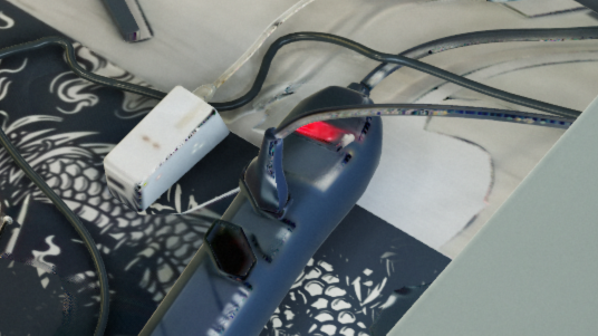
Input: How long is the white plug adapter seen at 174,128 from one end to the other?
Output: 0.07 metres
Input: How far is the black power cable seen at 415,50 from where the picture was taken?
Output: 1.53 metres
